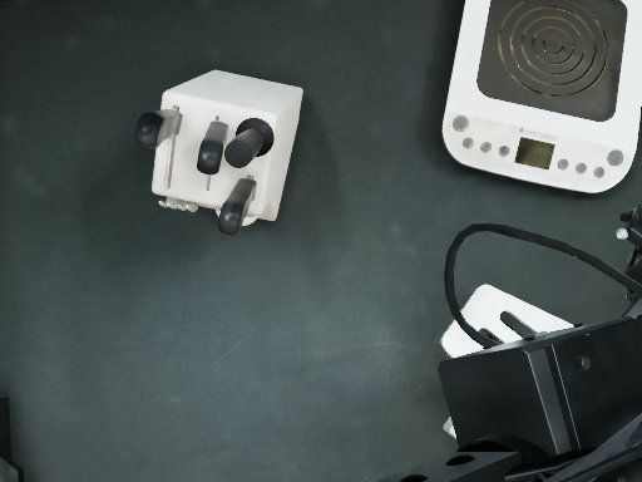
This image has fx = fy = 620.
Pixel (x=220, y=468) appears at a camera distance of 45.4 cm.
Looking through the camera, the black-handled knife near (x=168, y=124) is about 34.1 cm away.
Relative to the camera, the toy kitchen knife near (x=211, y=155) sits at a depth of 32.4 cm.
